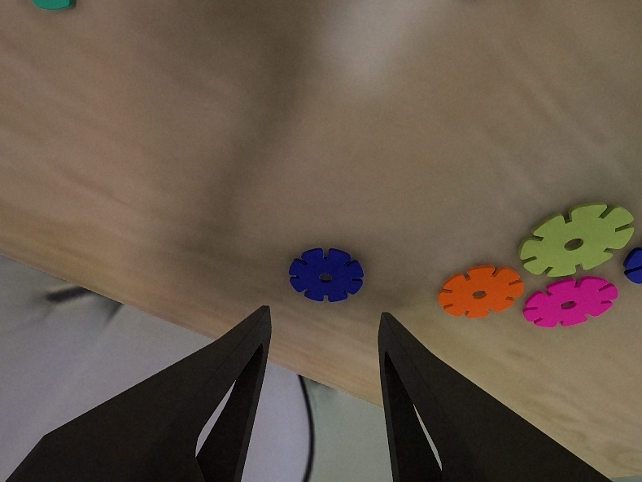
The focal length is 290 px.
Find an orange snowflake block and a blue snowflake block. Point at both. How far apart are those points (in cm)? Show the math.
Orange snowflake block: at (502, 282), depth ≈ 12.0 cm
Blue snowflake block: at (322, 265), depth ≈ 12.3 cm
Offset in the image plane ≈ 7.4 cm
Depth offset = 12.3 - 12.0 = 0.3 cm
Distance = sqrt(offset in the image plane^2 + depth offset^2) = sqrt(7.4^2 + 0.3^2) = 7.4 cm
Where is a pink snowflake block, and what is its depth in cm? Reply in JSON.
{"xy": [597, 290], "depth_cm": 11.8}
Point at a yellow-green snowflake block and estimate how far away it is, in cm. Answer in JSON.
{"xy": [580, 221], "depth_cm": 9.8}
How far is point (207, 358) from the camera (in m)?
0.072
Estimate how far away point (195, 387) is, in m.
0.060
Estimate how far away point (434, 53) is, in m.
0.073
